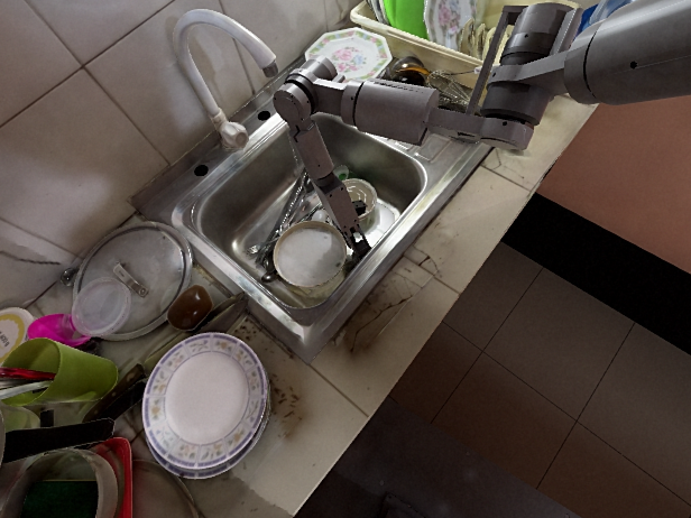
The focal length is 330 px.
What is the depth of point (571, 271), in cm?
136.7
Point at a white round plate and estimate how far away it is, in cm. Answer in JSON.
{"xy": [197, 388], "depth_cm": 51.5}
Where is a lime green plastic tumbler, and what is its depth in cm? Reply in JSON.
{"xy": [71, 372], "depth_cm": 46.6}
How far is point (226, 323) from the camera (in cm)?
55.8
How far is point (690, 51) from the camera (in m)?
0.20
